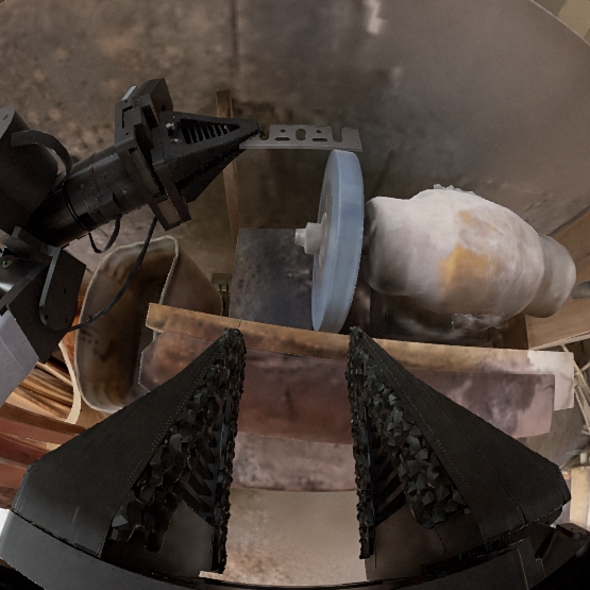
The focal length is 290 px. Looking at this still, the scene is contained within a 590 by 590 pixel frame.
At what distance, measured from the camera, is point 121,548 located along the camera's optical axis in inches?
0.90

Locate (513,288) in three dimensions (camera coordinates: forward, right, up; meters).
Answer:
(0.169, 0.158, 0.002)

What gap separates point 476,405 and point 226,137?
0.249 meters

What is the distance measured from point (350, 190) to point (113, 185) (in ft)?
0.522

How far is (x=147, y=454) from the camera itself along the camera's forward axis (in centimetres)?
3.6

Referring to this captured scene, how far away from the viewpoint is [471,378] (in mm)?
154

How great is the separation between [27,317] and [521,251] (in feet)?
1.111

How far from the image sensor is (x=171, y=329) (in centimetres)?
15.3

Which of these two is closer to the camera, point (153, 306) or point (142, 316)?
point (153, 306)

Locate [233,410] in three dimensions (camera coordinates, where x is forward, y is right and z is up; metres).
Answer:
(0.085, -0.019, -0.036)

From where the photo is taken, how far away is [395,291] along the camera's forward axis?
18.8 centimetres

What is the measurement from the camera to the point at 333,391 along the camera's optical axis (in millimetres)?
148

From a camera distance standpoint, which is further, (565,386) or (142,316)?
(142,316)

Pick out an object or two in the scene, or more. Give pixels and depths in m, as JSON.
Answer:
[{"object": "slotted metal plate", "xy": [352, 138], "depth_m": 0.201}, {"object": "dusty grinder motor", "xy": [470, 286], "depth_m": 0.166}, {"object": "blue grey grinding wheel", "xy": [330, 291], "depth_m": 0.163}]

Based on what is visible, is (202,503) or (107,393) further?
(107,393)

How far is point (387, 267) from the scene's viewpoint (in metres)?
0.176

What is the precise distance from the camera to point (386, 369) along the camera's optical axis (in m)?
0.066

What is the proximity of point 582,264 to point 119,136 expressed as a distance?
1.116 metres
